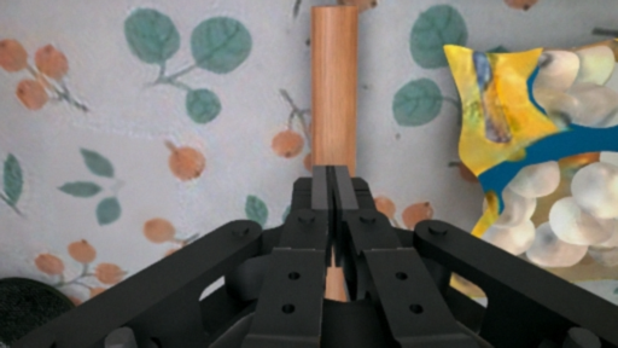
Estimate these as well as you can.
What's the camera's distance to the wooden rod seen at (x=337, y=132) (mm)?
213 mm.

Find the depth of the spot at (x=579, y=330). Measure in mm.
70 mm.

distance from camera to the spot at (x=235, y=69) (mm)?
224 mm.

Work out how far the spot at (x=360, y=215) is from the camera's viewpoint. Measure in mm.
104 mm.

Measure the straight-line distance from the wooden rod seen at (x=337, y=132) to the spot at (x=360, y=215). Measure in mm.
114 mm.

